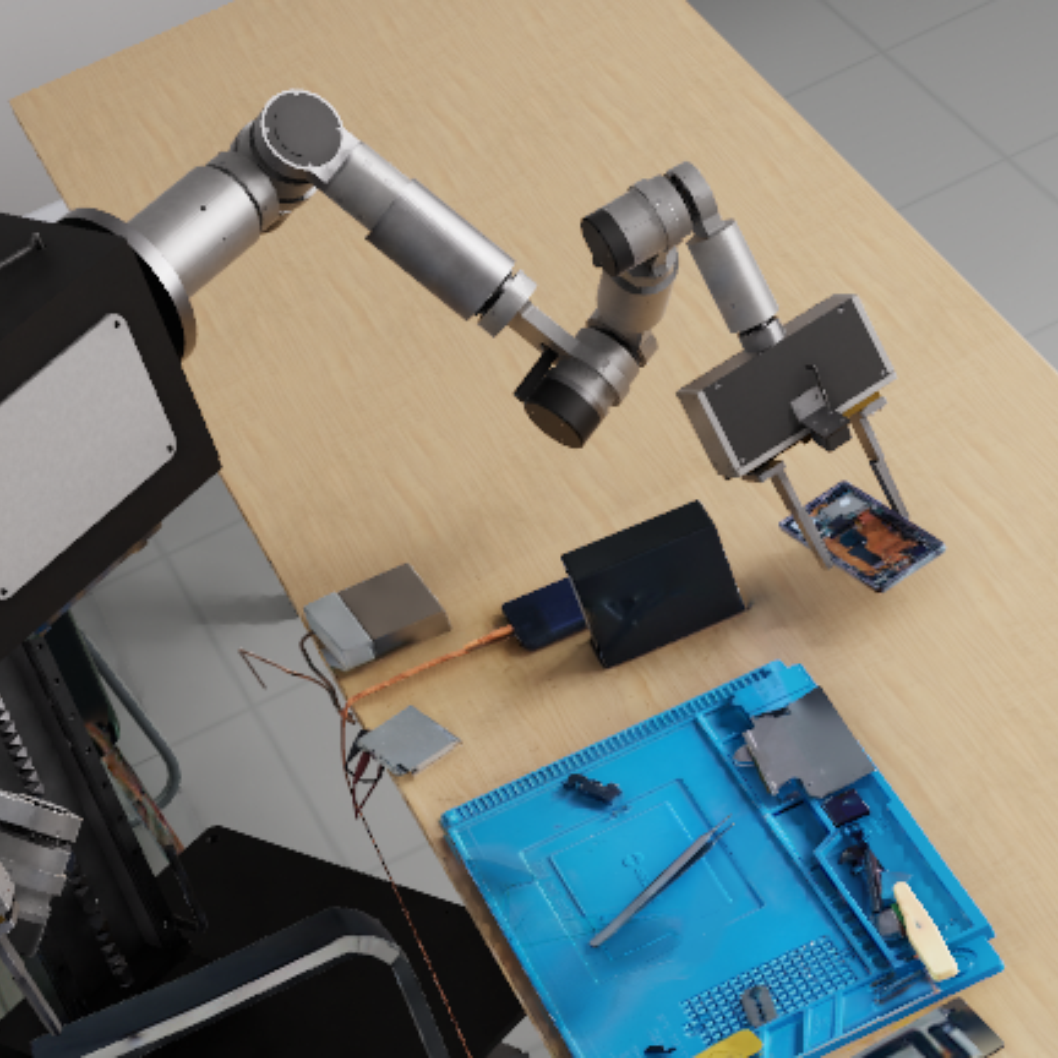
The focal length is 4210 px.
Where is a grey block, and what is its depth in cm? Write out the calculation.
Pixel: (373, 615)
Edge pixels: (321, 641), (433, 594)
Span in the image = sqrt((433 - 321)^2 + (641 - 594)^2) = 121 px
Physical span: about 10.3 cm
Depth = focal length * physical span / span in the image = 4210 * 10.3 / 121 = 358.4 cm
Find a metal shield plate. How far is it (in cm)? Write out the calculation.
Pixel: (829, 743)
Edge pixels: (756, 773), (847, 725)
Span in the image = sqrt((847 - 756)^2 + (773 - 725)^2) = 103 px
Physical span: about 7.9 cm
Depth = focal length * physical span / span in the image = 4210 * 7.9 / 103 = 322.9 cm
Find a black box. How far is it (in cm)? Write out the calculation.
Pixel: (669, 593)
Edge pixels: (583, 612), (724, 554)
Span in the image = sqrt((724 - 583)^2 + (612 - 554)^2) = 152 px
Physical span: about 12.3 cm
Depth = focal length * physical span / span in the image = 4210 * 12.3 / 152 = 340.7 cm
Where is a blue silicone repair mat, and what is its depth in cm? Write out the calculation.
Pixel: (522, 853)
Edge pixels: (531, 982), (906, 805)
Span in the image = sqrt((906 - 531)^2 + (982 - 805)^2) = 415 px
Physical span: about 30.8 cm
Depth = focal length * physical span / span in the image = 4210 * 30.8 / 415 = 312.5 cm
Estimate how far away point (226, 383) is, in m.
3.996
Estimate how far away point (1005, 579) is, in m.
3.354
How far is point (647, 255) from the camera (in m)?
3.300
